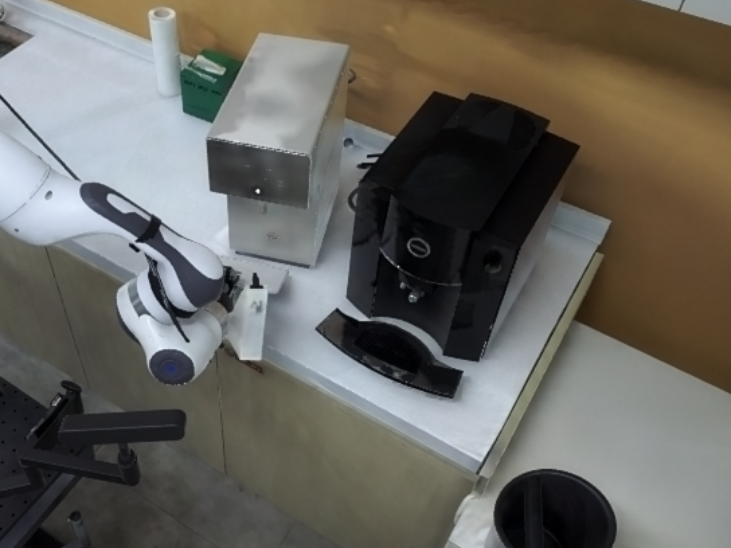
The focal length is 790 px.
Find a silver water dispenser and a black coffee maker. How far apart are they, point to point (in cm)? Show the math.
Silver water dispenser: at (274, 161), depth ≈ 128.9 cm
Black coffee maker: at (489, 220), depth ≈ 125.4 cm
Offset across the image ≈ 35.3 cm
Depth offset = 128.9 − 125.4 = 3.5 cm
Straight-line distance = √(offset across the image² + depth offset²) = √(35.3² + 3.5²) = 35.5 cm
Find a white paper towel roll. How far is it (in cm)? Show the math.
Position in the image: (165, 39)
Edges: (161, 6), (172, 97)
Apparent span = √((172 − 161)² + (97 − 6)²) = 92 px
Actual span ≈ 22.3 cm
Depth = focal length × actual span / apparent span = 790 × 22.3 / 92 = 191.5 cm
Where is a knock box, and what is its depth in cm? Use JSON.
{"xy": [571, 515], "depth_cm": 129.3}
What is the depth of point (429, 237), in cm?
124.5
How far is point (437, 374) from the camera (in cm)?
138.5
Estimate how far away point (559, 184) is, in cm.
133.8
